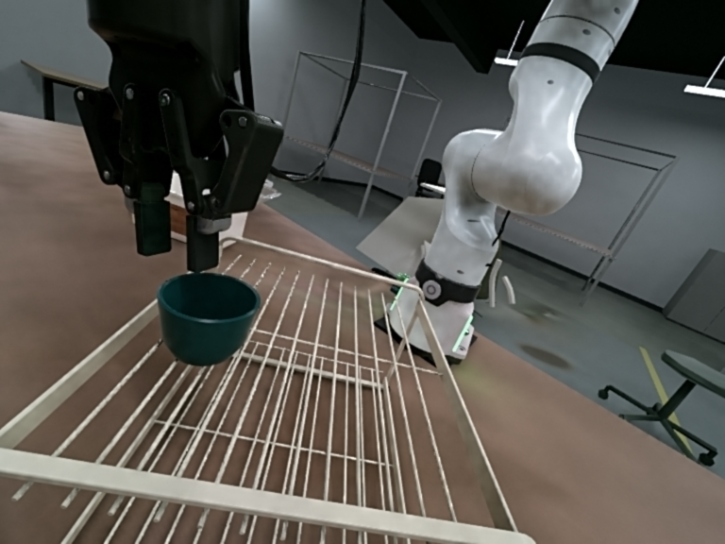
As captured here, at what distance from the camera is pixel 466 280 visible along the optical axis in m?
0.548

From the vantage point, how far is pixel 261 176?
0.193m

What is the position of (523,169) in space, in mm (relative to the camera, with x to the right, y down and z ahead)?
(215, -137, 427)

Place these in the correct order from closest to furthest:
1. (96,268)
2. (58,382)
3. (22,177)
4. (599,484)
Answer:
1. (58,382)
2. (599,484)
3. (96,268)
4. (22,177)

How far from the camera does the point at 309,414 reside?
0.405m

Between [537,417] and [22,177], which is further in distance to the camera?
[22,177]

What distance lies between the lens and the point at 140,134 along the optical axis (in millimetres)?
190

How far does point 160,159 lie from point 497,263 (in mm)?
1901

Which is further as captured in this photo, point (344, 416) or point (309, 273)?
point (309, 273)

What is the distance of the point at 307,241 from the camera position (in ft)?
3.200

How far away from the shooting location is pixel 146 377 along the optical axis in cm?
37.8

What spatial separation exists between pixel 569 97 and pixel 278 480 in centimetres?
59.0

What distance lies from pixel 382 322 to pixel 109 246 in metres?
0.544

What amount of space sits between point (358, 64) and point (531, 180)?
27.3 centimetres

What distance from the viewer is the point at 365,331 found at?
0.619 meters

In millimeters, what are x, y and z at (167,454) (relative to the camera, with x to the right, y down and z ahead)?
(-188, 176, 309)

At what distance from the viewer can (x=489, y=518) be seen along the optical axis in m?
0.351

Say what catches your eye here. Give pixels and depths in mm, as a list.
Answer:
- white wire rack (259, 501): 136 mm
- teal cup (196, 309): 248 mm
